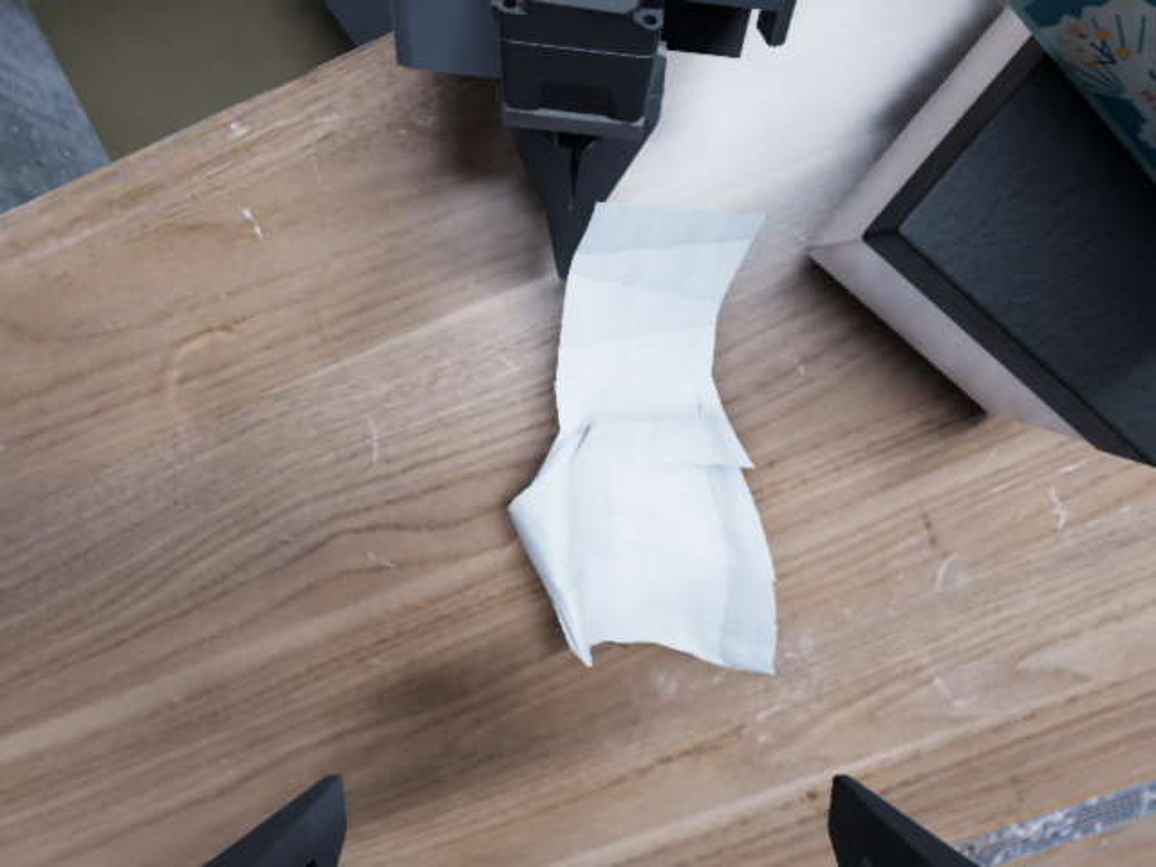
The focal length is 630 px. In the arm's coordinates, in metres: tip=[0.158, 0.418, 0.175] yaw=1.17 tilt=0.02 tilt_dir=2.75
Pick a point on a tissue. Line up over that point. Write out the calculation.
Tissue: pixel (613, 474)
Going straight down, the gripper lands at: (582, 519)
Offset right in the picture ≈ 0.014 m
Offset up in the picture ≈ 0.021 m
Picture right, in the arm's axes = (cos(yaw), sin(yaw)) = (cos(1.17), sin(1.17)) = (0.390, 0.921)
Picture up, in the arm's axes = (-sin(yaw), cos(yaw)) = (-0.921, 0.390)
Move = offset right × picture right + offset up × picture up = 0.014 × (0.390, 0.921) + 0.021 × (-0.921, 0.390) = (-0.014, 0.021) m
Goal = tip + move = (0.158, 0.418) + (-0.014, 0.021) = (0.144, 0.439) m
Distance to move = √((-0.014)² + 0.021²) = 0.025 m
Already lined up (within 0.02 m)? 0.025 ≥ 0.02, so no
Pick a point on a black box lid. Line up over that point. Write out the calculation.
Black box lid: pixel (1077, 215)
Going straight down, the gripper lands at: (582, 519)
Offset right in the picture ≈ 0.142 m
Offset up in the picture ≈ 0.123 m
Picture right, in the arm's axes = (cos(yaw), sin(yaw)) = (cos(1.17), sin(1.17)) = (0.390, 0.921)
Picture up, in the arm's axes = (-sin(yaw), cos(yaw)) = (-0.921, 0.390)
Move = offset right × picture right + offset up × picture up = 0.142 × (0.390, 0.921) + 0.123 × (-0.921, 0.390) = (-0.058, 0.179) m
Goal = tip + move = (0.158, 0.418) + (-0.058, 0.179) = (0.100, 0.597) m
Distance to move = √((-0.058)² + 0.179²) = 0.188 m
Already lined up (within 0.02 m)? 0.188 ≥ 0.02, so no
